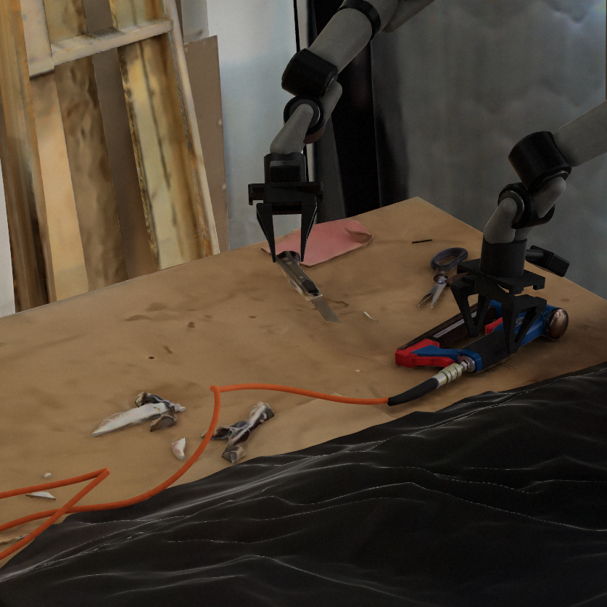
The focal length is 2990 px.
### Please tell me the depth of the crumpled grey scrap at [234, 447] as seen from the camera. Tell me briefly.
Depth: 12.0 ft.

### nearer the camera? point [375, 213] or point [395, 555]
Answer in a sentence.
Point [395, 555] sits closer.

### Where along the depth axis is the silver utility knife at [304, 287], counting from the camera? Tell me briefly.
Somewhere near 13.0 ft.

### Which is at less depth: point [372, 423] or point [518, 76]? Answer in a sentence.
Point [372, 423] is in front.

### I'd like the distance from the camera to point [319, 493]. Tell me briefly.
About 11.1 ft from the camera.

